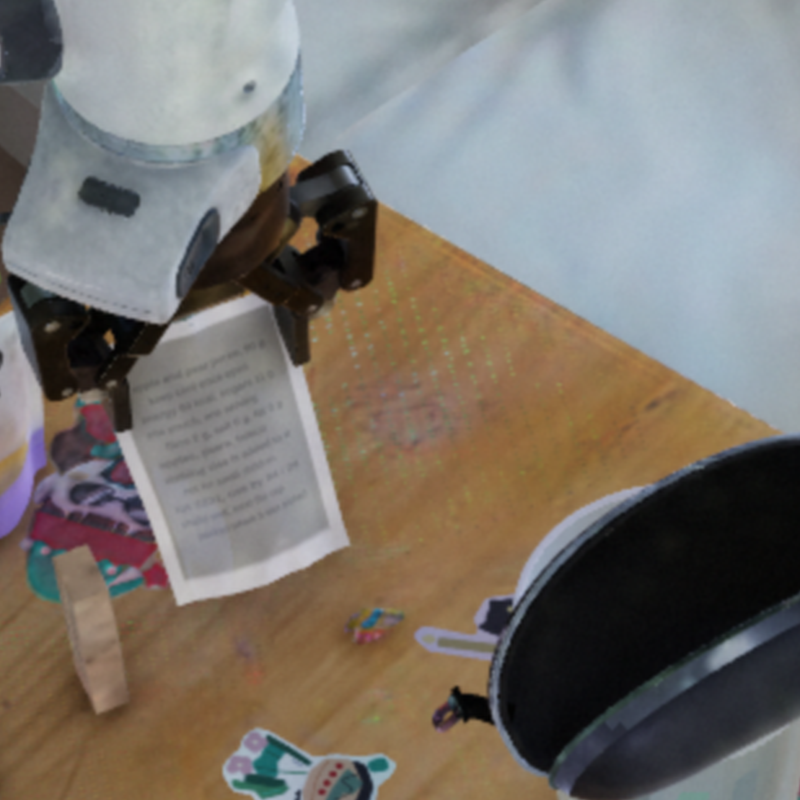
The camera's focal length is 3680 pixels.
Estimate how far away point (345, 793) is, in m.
1.441
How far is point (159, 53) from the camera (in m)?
1.216
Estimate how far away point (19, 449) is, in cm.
152.1
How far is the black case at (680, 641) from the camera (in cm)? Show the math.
Real size ≈ 9.3 cm
Edge pixels: (609, 510), (739, 750)
Size in the image = √((739 − 609)² + (750 − 510)²) = 273 px
Distance = focal length × real size ÷ size in the image = 3680 × 9.3 ÷ 273 = 125.4 cm
